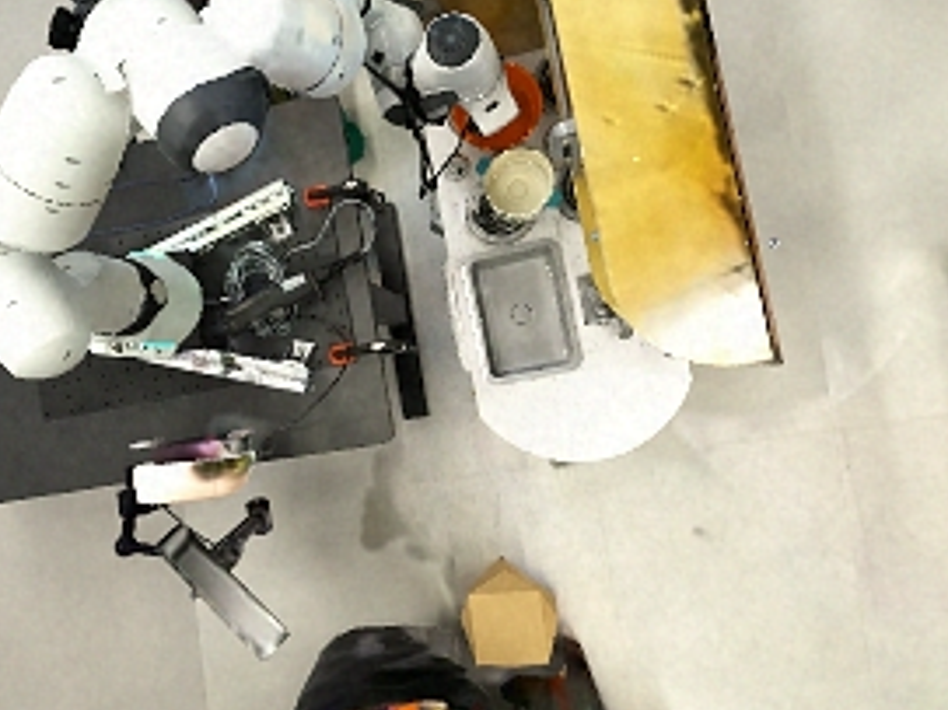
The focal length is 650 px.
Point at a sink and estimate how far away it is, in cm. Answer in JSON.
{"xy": [508, 309], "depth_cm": 128.4}
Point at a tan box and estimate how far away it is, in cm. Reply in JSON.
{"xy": [519, 606], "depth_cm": 159.4}
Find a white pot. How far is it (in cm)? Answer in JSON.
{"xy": [508, 183], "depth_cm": 119.7}
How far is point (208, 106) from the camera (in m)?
0.576
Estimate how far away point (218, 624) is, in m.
1.942
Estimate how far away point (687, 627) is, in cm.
168.5
